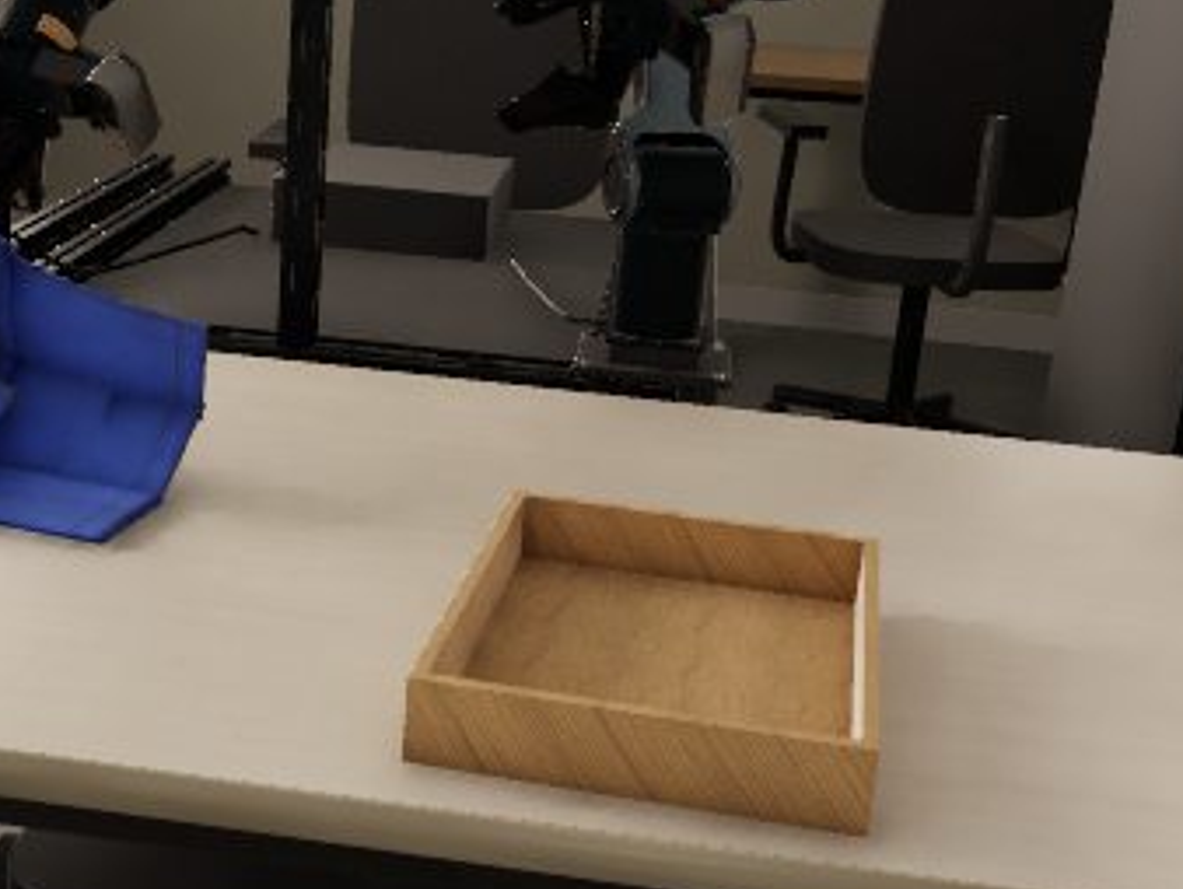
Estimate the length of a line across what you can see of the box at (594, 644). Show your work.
Physical size ≈ 21.3 cm
Opposite edges: (438, 620), (877, 689)
Apparent size = √((877 − 438)² + (689 − 620)²) = 444 px
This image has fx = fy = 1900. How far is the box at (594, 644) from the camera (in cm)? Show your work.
Depth = focal length × physical size ÷ apparent size = 1900 × 21.3 ÷ 444 = 91.1 cm
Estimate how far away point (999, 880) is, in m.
0.81
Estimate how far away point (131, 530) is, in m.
1.14
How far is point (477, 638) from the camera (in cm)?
100.9
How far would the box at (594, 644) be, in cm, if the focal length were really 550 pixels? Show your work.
Depth = focal length × physical size ÷ apparent size = 550 × 21.3 ÷ 444 = 26.4 cm
